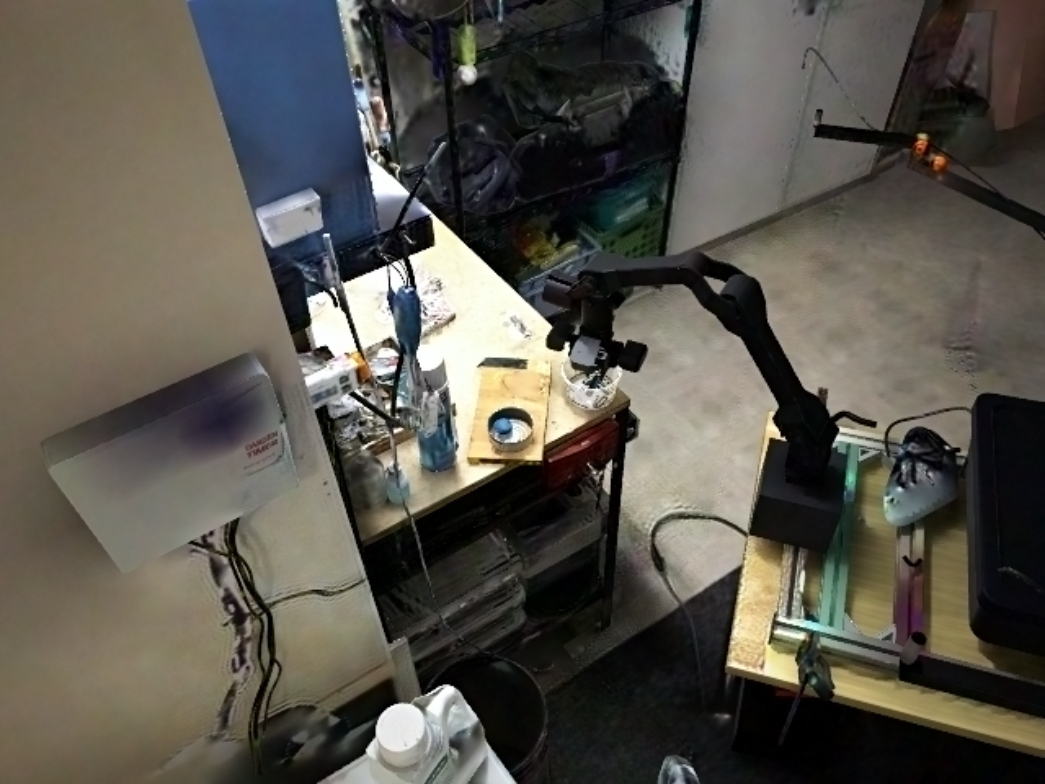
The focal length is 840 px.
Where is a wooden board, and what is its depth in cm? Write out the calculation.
Location: (521, 389)
Opposite edges: (475, 407), (546, 414)
Size in the image = sqrt((546 - 475)^2 + (414 - 407)^2) = 71 px
True size ≈ 13.9 cm
Depth = focal length * true size / size in the image = 840 * 13.9 / 71 = 164.5 cm
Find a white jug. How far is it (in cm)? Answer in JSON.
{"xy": [444, 748], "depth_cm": 96.6}
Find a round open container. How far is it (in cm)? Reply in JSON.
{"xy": [511, 414], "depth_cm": 158.4}
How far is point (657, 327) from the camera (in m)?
3.165
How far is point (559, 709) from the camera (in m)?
2.144
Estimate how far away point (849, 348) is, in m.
3.043
